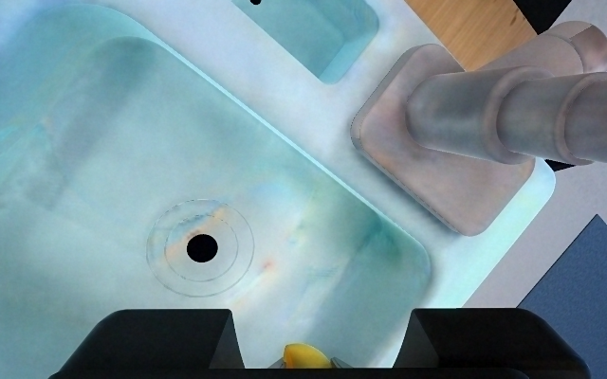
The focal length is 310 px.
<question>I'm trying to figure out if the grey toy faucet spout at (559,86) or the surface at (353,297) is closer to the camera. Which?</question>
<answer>The grey toy faucet spout at (559,86)</answer>
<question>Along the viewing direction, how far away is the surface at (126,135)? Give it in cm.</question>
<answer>16.3cm</answer>
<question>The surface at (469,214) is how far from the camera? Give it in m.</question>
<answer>0.145m</answer>
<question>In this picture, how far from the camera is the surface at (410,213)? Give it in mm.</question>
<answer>148mm</answer>
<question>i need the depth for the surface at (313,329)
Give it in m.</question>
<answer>0.215m</answer>
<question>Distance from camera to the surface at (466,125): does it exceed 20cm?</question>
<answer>No</answer>
